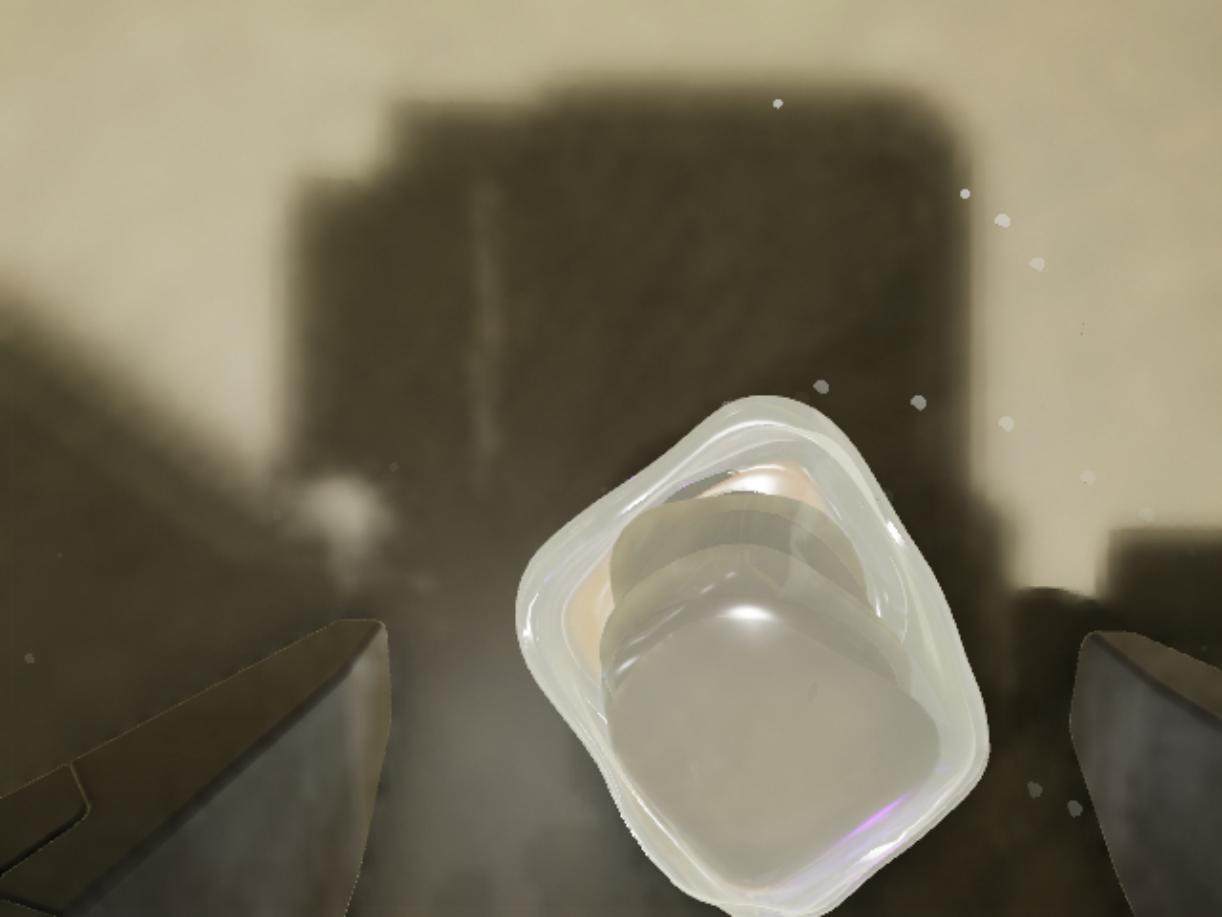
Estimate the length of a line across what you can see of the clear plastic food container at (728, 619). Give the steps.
Physical span: about 4.1 cm
Edge pixels: (622, 478), (903, 851)
Span in the image = sqrt((903 - 622)^2 + (851 - 478)^2) = 467 px
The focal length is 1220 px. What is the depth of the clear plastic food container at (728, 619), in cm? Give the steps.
Depth = focal length * physical span / span in the image = 1220 * 4.1 / 467 = 10.7 cm
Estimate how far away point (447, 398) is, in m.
0.13
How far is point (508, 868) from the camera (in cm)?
12.4
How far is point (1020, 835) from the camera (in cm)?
12.5
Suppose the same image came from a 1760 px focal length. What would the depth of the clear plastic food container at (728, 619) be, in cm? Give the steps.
Depth = focal length * physical span / span in the image = 1760 * 4.1 / 467 = 15.5 cm
